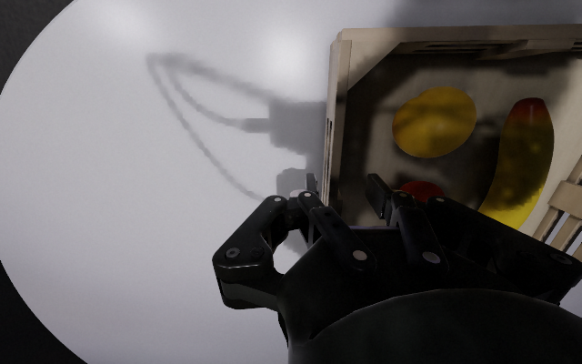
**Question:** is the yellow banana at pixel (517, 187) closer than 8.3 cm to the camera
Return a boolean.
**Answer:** false

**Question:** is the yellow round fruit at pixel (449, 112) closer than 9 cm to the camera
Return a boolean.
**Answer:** false

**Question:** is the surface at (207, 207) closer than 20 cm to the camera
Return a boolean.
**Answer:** false

